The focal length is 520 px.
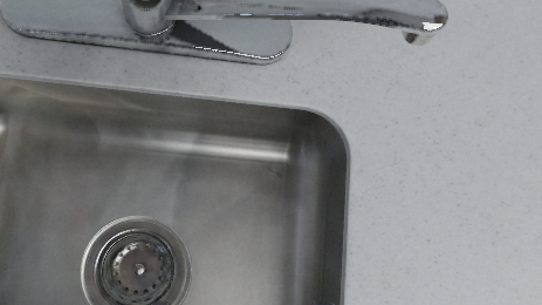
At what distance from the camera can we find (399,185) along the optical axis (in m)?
0.462

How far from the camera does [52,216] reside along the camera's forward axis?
55.1cm

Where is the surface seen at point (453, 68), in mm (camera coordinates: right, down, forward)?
(168, -77, 491)

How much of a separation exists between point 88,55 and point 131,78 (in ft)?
0.139

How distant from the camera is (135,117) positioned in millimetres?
563

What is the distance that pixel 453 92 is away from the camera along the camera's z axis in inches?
19.16

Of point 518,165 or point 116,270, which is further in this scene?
point 116,270

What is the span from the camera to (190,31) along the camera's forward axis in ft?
1.441

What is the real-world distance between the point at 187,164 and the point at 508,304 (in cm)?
34.5

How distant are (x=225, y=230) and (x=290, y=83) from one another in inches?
7.88

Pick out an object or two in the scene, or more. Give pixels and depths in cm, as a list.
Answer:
- faucet base plate (33,4): 42.8 cm
- sink drain strainer (135,265): 58.7 cm
- chrome faucet spout (232,1): 37.8 cm

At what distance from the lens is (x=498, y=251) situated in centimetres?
46.4

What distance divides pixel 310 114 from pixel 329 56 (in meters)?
0.065

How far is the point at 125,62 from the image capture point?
444mm

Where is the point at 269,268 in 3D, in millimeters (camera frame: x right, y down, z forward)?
(-2, 129, 577)

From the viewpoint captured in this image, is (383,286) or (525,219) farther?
(525,219)

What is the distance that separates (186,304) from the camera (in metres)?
0.557
